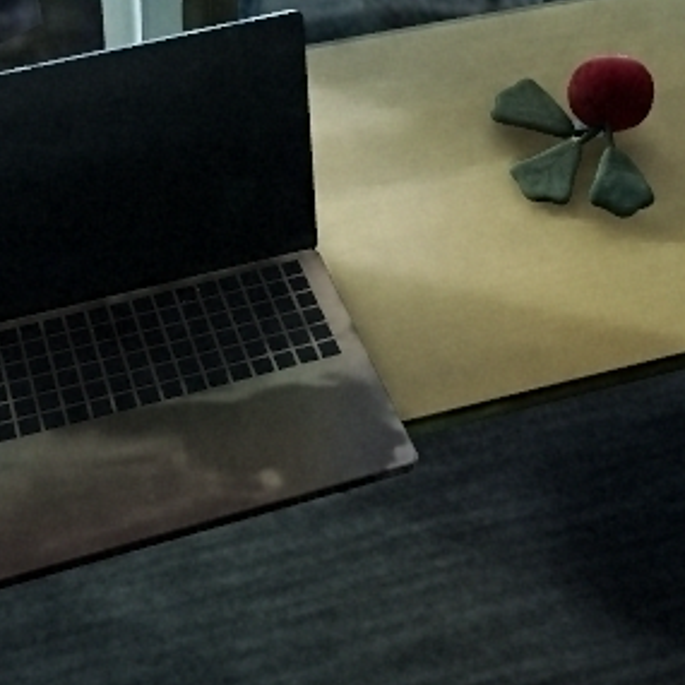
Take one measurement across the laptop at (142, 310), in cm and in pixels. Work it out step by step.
Real size ≈ 37.4 cm
Opposite edges: (75, 55), (200, 531)
Apparent size = √((200 - 75)² + (531 - 55)²) = 492 px
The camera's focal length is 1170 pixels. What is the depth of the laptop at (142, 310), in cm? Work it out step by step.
Distance = focal length × real size / apparent size = 1170 × 37.4 / 492 = 88.9 cm
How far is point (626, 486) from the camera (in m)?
1.724
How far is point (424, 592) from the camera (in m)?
1.611
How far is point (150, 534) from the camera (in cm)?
83.7
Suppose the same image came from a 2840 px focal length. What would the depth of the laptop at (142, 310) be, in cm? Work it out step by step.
Distance = focal length × real size / apparent size = 2840 × 37.4 / 492 = 215.9 cm
